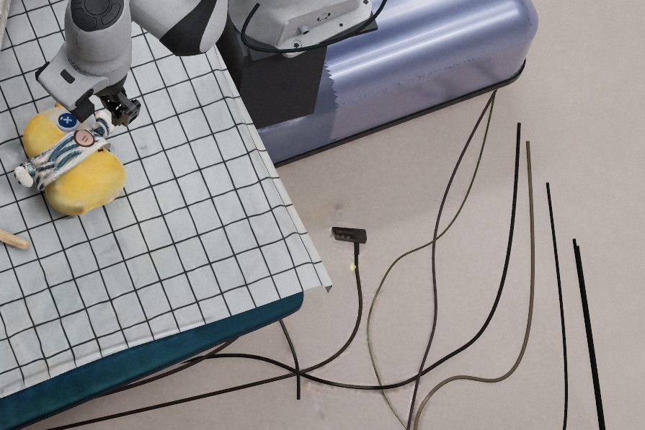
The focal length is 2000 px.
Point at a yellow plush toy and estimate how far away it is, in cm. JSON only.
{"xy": [58, 155], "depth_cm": 286.2}
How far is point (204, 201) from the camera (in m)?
2.96
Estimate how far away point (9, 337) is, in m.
2.85
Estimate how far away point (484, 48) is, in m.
3.52
